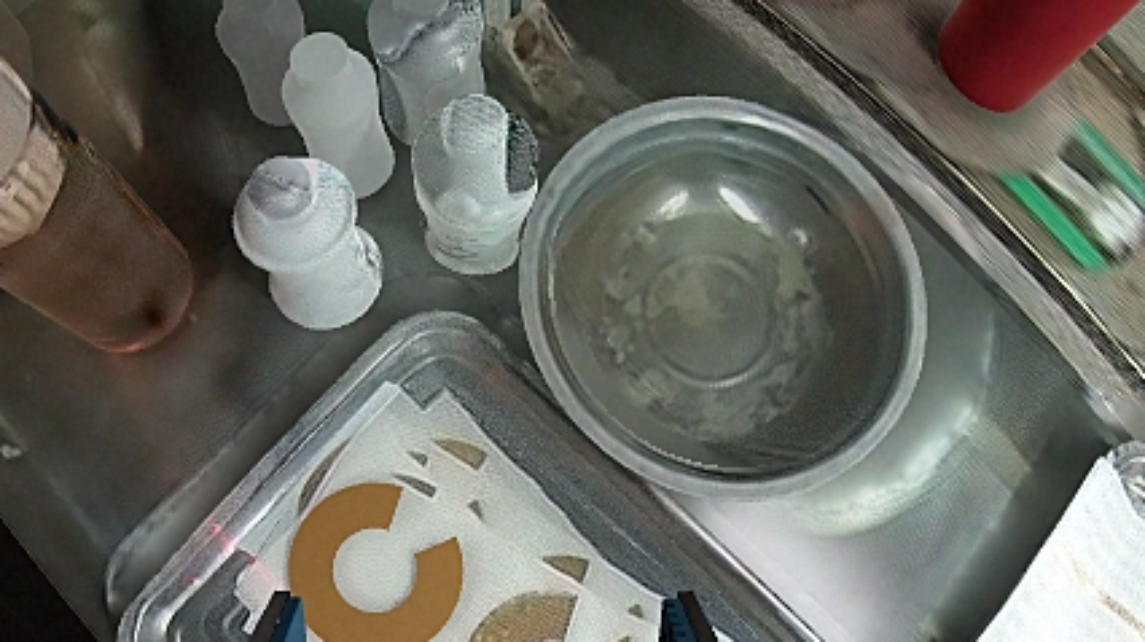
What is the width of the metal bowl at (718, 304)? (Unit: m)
roughly 0.206m
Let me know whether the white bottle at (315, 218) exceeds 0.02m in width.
yes
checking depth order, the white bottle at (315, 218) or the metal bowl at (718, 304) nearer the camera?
the white bottle
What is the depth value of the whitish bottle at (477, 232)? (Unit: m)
roughly 0.399m
